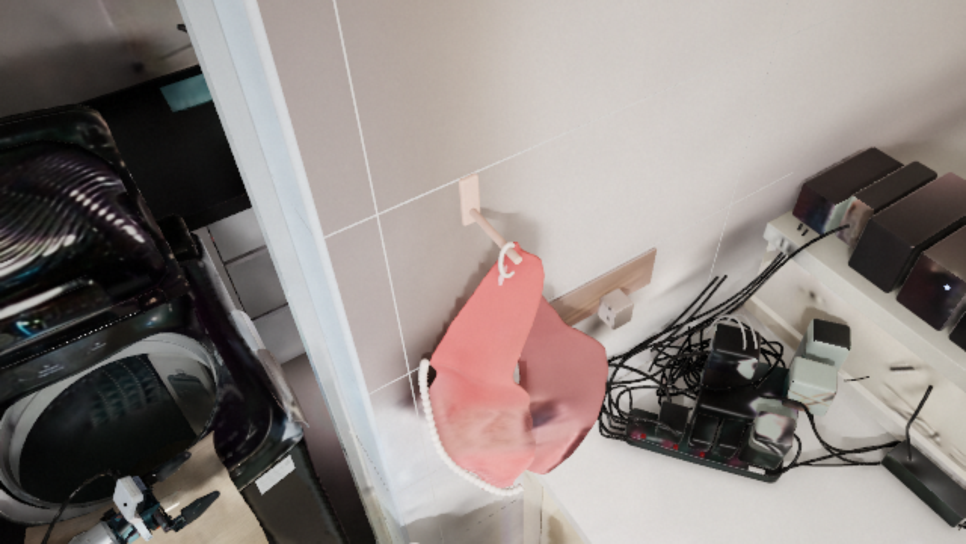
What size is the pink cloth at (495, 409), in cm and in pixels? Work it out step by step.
Real size ≈ 26.5 cm
Edge pixels: (452, 469), (561, 318)
Apparent size = sqrt((561 - 452)^2 + (469 - 318)^2) = 186 px
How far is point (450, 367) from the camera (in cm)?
97.7
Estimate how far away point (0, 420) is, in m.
1.452
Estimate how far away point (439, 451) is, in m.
1.013
